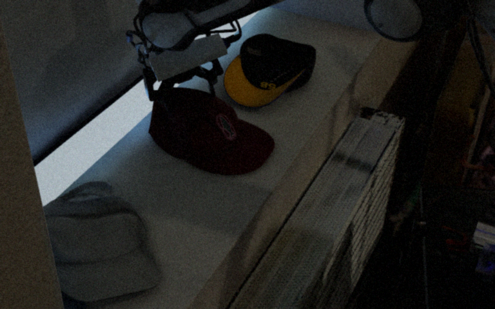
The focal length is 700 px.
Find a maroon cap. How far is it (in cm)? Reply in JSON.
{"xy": [237, 141], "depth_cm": 142.8}
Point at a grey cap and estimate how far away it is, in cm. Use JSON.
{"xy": [112, 264], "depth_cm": 112.8}
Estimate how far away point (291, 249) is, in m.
1.458
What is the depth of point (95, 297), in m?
1.080
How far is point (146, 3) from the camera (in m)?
1.086
